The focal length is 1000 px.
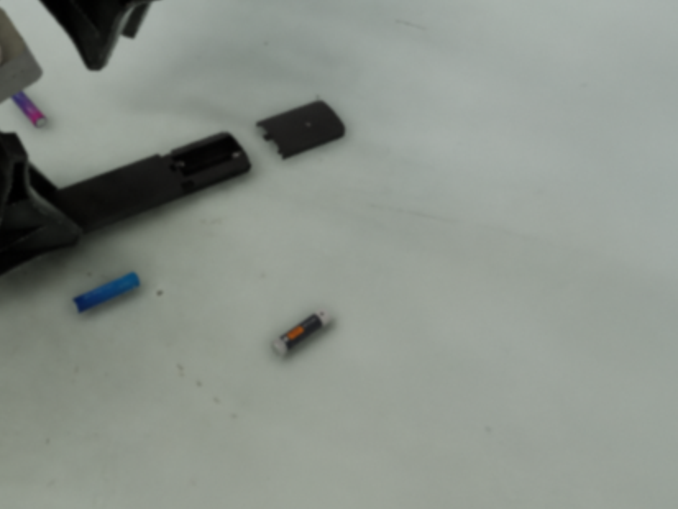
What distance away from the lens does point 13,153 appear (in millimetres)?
530

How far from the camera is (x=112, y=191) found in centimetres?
66.1

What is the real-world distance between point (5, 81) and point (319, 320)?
9.35 inches

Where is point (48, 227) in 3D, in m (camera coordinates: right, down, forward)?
(-0.182, -0.017, 0.616)

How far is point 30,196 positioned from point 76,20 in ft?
0.51

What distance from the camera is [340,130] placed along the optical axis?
73.5cm

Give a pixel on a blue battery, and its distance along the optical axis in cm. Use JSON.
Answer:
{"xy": [81, 302], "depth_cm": 60.9}

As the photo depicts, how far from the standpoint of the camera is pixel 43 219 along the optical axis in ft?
1.99

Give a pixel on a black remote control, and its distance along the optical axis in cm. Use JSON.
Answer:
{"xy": [91, 207], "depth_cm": 65.1}

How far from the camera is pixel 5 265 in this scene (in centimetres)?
60.2

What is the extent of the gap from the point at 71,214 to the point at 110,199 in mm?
28

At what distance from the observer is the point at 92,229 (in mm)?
650

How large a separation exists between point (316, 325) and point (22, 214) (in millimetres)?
192

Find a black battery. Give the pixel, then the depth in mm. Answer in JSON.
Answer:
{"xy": [306, 332], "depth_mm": 618}

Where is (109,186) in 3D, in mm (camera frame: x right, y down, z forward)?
(-154, -46, 664)

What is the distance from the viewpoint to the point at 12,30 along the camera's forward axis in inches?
19.95

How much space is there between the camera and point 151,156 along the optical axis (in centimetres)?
68.8
